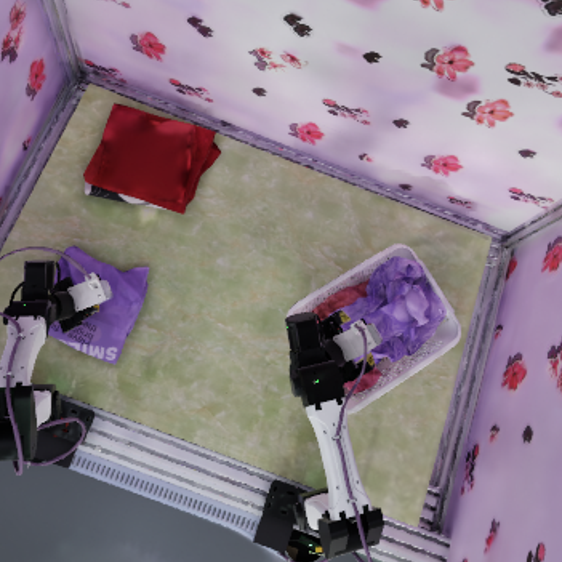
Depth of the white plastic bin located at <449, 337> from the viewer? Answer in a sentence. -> I'd say 5.6 feet.
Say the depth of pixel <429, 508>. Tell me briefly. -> 5.7 feet from the camera.
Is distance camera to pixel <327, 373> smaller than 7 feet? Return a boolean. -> True
